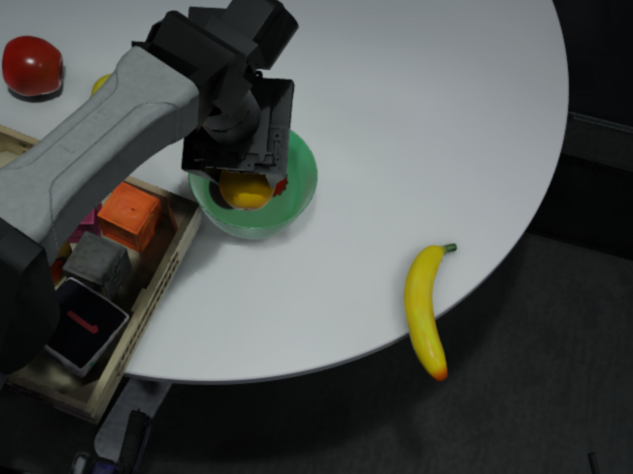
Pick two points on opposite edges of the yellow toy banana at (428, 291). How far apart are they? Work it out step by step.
True size ~ 15.7 cm
Edge pixels: (423, 366), (432, 245)
Apparent size = sqrt((432 - 423)**2 + (366 - 245)**2) = 121 px
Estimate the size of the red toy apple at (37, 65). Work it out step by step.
True size ~ 7.6 cm
Edge pixels: (1, 65), (63, 65)
Apparent size = 63 - 1 = 62 px
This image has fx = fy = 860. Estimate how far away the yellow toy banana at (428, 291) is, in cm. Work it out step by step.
Depth = focal length * true size / apparent size = 860 * 15.7 / 121 = 111.6 cm
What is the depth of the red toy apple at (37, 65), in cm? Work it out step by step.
Depth = focal length * true size / apparent size = 860 * 7.6 / 62 = 105.4 cm
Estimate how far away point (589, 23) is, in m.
1.82
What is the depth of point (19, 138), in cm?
104.2
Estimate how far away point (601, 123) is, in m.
2.11
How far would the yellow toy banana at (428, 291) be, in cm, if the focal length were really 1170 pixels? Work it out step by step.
Depth = focal length * true size / apparent size = 1170 * 15.7 / 121 = 151.8 cm
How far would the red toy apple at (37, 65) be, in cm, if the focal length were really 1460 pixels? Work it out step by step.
Depth = focal length * true size / apparent size = 1460 * 7.6 / 62 = 179.0 cm
